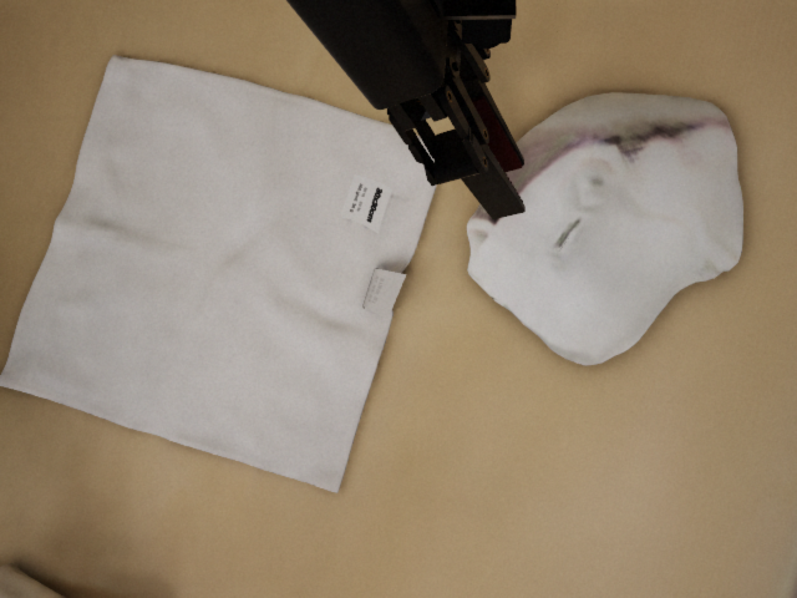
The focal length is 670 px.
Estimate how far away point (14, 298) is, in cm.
58.6
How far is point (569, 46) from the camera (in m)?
0.547
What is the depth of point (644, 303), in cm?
51.4
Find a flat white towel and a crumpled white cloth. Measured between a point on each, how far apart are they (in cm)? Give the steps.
Flat white towel: at (280, 231), depth ≈ 55.8 cm
Crumpled white cloth: at (594, 224), depth ≈ 50.6 cm
Gap in the image plane ≈ 24.4 cm
Depth gap = 55.8 - 50.6 = 5.2 cm
Distance = sqrt(gap in the image plane^2 + depth gap^2) = sqrt(24.4^2 + 5.2^2) = 24.9 cm
